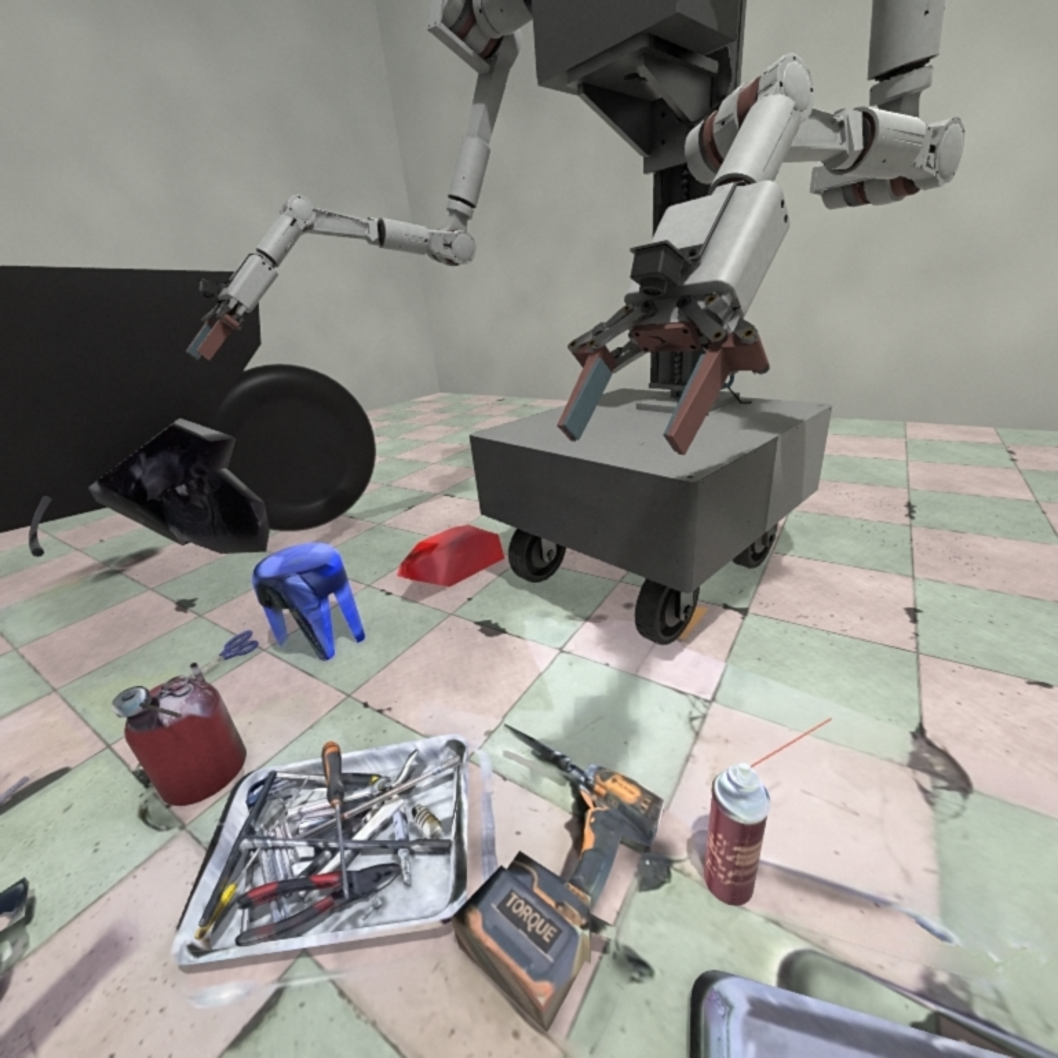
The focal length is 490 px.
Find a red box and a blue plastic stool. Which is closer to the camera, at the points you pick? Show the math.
Red box: pixel (463, 544), depth ≈ 122.1 cm
Blue plastic stool: pixel (302, 572), depth ≈ 95.3 cm
Compare the depths: 95.3 < 122.1
Closer: blue plastic stool
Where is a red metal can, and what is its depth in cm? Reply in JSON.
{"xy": [183, 750], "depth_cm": 71.1}
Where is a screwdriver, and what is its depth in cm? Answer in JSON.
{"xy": [328, 761], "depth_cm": 72.7}
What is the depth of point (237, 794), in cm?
72.0
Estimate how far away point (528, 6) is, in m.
0.816
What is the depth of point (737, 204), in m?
0.324
